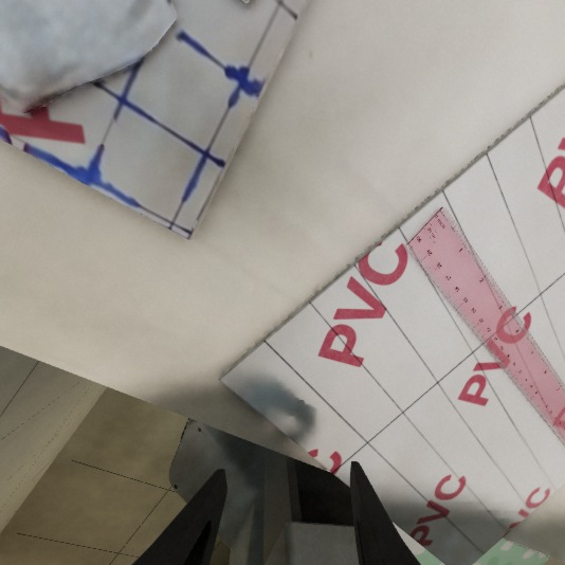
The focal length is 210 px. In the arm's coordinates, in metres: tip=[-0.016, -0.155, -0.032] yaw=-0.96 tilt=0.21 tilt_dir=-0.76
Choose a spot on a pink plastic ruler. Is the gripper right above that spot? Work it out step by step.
Pink plastic ruler: at (494, 321)
Where the gripper would land: (283, 423)
Gap right in the picture: about 0.134 m
Gap up in the picture: about 0.053 m
Picture right, in the arm's axes = (cos(yaw), sin(yaw)) = (cos(-0.96), sin(-0.96)) = (0.574, -0.819)
Picture up, in the arm's axes = (-sin(yaw), cos(yaw)) = (0.819, 0.574)
Move = gap right * picture right + gap up * picture up = 0.134 * (0.574, -0.819) + 0.053 * (0.819, 0.574) = (0.120, -0.079) m
Target = tip + move = (-0.016, -0.155) + (0.120, -0.079) = (0.104, -0.234) m
Distance to move = sqrt(0.120^2 + (-0.079)^2) = 0.144 m
Lined up (within 0.02 m)? 0.144 >= 0.02, so no
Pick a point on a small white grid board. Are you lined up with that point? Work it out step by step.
Small white grid board: at (134, 129)
Where the gripper would land: (283, 423)
Gap right in the picture: about -0.051 m
Gap up in the picture: about 0.141 m
Picture right, in the arm's axes = (cos(yaw), sin(yaw)) = (cos(-0.96), sin(-0.96)) = (0.574, -0.819)
Picture up, in the arm's axes = (-sin(yaw), cos(yaw)) = (0.819, 0.574)
Move = gap right * picture right + gap up * picture up = -0.051 * (0.574, -0.819) + 0.141 * (0.819, 0.574) = (0.086, 0.123) m
Target = tip + move = (-0.016, -0.155) + (0.086, 0.123) = (0.070, -0.032) m
Distance to move = sqrt(0.086^2 + 0.123^2) = 0.150 m
Lined up (within 0.02 m)? 0.150 >= 0.02, so no
